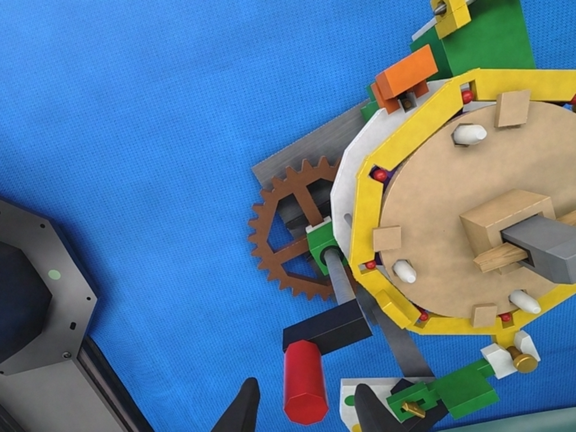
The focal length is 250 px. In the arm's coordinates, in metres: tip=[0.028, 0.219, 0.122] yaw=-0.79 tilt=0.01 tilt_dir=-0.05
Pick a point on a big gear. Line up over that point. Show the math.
Big gear: pixel (301, 194)
Spot straight below the gripper: (303, 353)
Offset right in the image ≈ 0.004 m
Offset up in the image ≈ 0.050 m
Image right, in the arm's axes = (cos(yaw), sin(yaw)) = (cos(-0.79), sin(-0.79)) = (0.704, -0.710)
Image up, in the arm's axes = (-sin(yaw), cos(yaw)) = (0.710, 0.704)
Move = offset right × image right + offset up × image up = 0.004 × (0.704, -0.710) + 0.050 × (0.710, 0.704) = (0.038, 0.032) m
New position = tip + move = (0.028, 0.219) + (0.038, 0.032) = (0.066, 0.251) m
Length of the move = √(0.038² + 0.032²) = 0.050 m
Already lined up (within 0.02 m)? 0.050 ≥ 0.02, so no
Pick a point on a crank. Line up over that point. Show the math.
Crank: pixel (340, 334)
Spot straight below the gripper: (303, 353)
Offset right in the image ≈ 0.016 m
Offset up in the image ≈ 0.011 m
Image right, in the arm's axes = (cos(yaw), sin(yaw)) = (cos(-0.79), sin(-0.79)) = (0.704, -0.710)
Image up, in the arm's axes = (-sin(yaw), cos(yaw)) = (0.710, 0.704)
Move = offset right × image right + offset up × image up = 0.016 × (0.704, -0.710) + 0.011 × (0.710, 0.704) = (0.019, -0.004) m
New position = tip + move = (0.028, 0.219) + (0.019, -0.004) = (0.047, 0.215) m
Length of the move = √(0.019² + (-0.004)²) = 0.019 m
Already lined up (within 0.02 m)? 0.019 < 0.02, so yes
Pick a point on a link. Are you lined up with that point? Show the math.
Link: pixel (477, 392)
Spot straight below the gripper: (303, 353)
Offset right in the image ≈ 0.101 m
Offset up in the image ≈ -0.044 m
Image right, in the arm's axes = (cos(yaw), sin(yaw)) = (cos(-0.79), sin(-0.79)) = (0.704, -0.710)
Image up, in the arm's axes = (-sin(yaw), cos(yaw)) = (0.710, 0.704)
Move = offset right × image right + offset up × image up = 0.101 × (0.704, -0.710) + (-0.044) × (0.710, 0.704) = (0.040, -0.103) m
New position = tip + move = (0.028, 0.219) + (0.040, -0.103) = (0.068, 0.116) m
Length of the move = √(0.040² + (-0.103)²) = 0.110 m
Lined up (within 0.02 m)? 0.110 ≥ 0.02, so no
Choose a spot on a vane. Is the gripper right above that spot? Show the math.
Vane: pixel (401, 264)
Spot straight below the gripper: (303, 353)
Offset right in the image ≈ 0.052 m
Offset up in the image ≈ 0.033 m
Image right, in the arm's axes = (cos(yaw), sin(yaw)) = (cos(-0.79), sin(-0.79)) = (0.704, -0.710)
Image up, in the arm's axes = (-sin(yaw), cos(yaw)) = (0.710, 0.704)
Move = offset right × image right + offset up × image up = 0.052 × (0.704, -0.710) + 0.033 × (0.710, 0.704) = (0.060, -0.014) m
New position = tip + move = (0.028, 0.219) + (0.060, -0.014) = (0.088, 0.205) m
Length of the move = √(0.060² + (-0.014)²) = 0.062 m
Lined up (within 0.02 m)? 0.062 ≥ 0.02, so no
